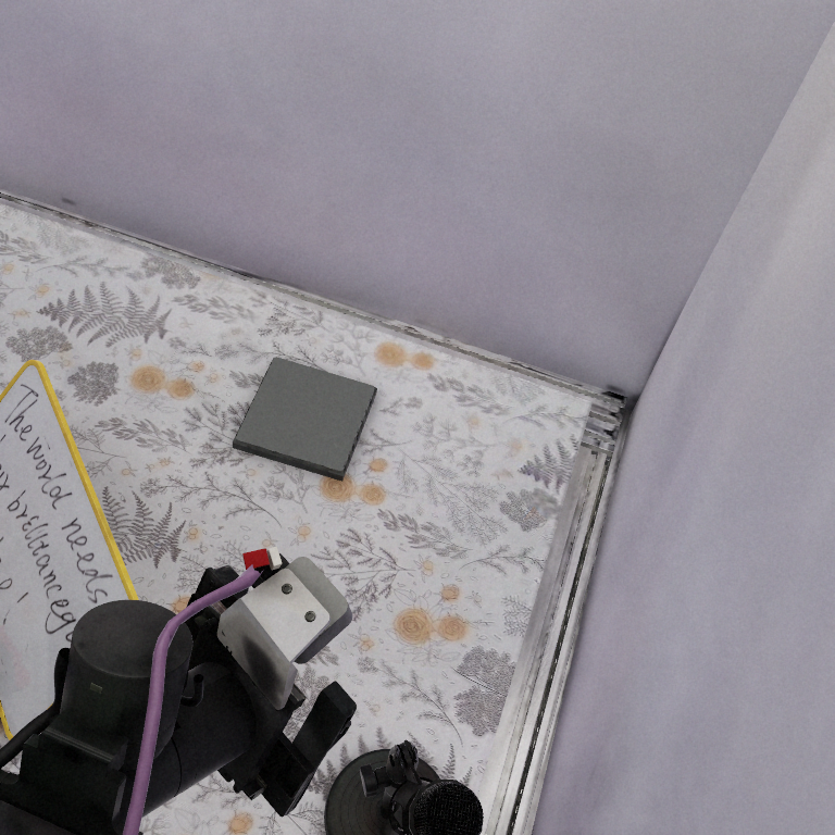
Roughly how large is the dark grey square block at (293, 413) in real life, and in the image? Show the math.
Physical size: about 13.1 cm
Opposite edges: (252, 401), (360, 434)
Apparent size = sqrt((360 - 252)^2 + (434 - 401)^2) = 113 px
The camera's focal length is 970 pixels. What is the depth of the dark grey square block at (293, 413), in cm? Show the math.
Depth = focal length * physical size / apparent size = 970 * 13.1 / 113 = 112.5 cm
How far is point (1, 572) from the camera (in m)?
0.906
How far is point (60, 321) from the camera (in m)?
1.167
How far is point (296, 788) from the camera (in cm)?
57.3
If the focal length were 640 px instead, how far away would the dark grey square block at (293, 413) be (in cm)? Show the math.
Depth = focal length * physical size / apparent size = 640 * 13.1 / 113 = 74.2 cm
